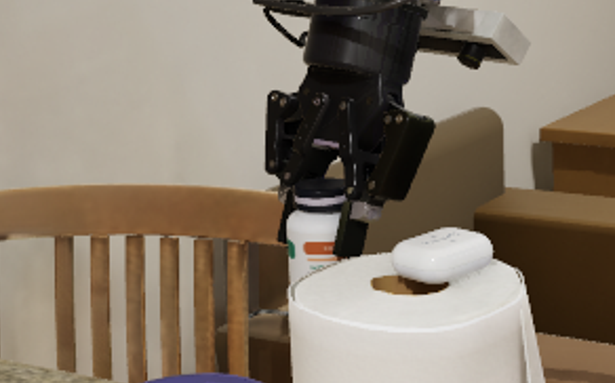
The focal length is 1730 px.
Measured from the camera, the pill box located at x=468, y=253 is 103 centimetres away.
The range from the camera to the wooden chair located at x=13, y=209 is 216 centimetres.
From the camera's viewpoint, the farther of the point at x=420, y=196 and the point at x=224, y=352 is the point at x=420, y=196.
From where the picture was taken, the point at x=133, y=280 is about 215 centimetres away.
